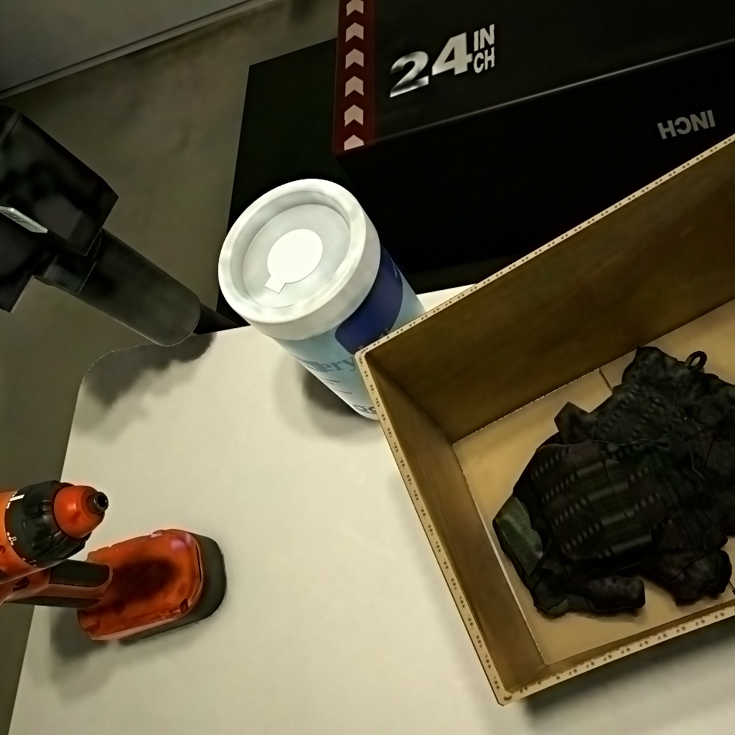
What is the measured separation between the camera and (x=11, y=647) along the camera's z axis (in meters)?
1.70

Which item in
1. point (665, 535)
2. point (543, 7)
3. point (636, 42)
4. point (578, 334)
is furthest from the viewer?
point (543, 7)

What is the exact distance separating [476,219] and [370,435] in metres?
0.99

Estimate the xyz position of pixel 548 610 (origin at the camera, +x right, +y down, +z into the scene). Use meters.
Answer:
(0.125, 0.167, 0.433)

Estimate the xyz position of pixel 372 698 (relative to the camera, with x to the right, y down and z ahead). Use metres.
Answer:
(0.004, 0.258, 0.491)

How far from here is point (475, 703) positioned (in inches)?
18.24

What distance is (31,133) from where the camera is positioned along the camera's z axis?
0.41m

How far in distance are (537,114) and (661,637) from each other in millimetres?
1082

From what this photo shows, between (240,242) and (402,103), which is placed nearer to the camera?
(240,242)

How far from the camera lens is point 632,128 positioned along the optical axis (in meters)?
1.18

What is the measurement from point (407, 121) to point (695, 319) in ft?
2.82

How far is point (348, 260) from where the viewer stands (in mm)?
387

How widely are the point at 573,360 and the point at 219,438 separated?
13.91 inches

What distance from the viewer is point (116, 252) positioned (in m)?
0.55

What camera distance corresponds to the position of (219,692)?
1.762 feet

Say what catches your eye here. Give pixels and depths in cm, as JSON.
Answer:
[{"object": "black glove", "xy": [594, 489], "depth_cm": 41.2}, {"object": "orange cordless drill", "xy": [130, 571], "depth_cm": 53.0}]

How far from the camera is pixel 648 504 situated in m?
0.41

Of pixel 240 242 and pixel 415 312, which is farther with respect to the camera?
pixel 415 312
